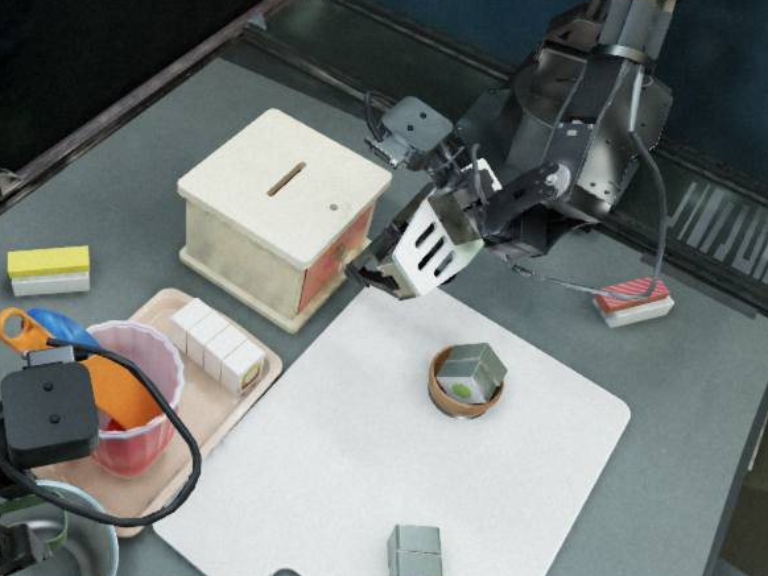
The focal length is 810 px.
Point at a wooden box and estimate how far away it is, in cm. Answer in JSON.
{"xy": [310, 202], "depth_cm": 75.2}
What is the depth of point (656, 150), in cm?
102.1
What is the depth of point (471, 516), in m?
0.68
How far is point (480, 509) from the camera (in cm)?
68.4
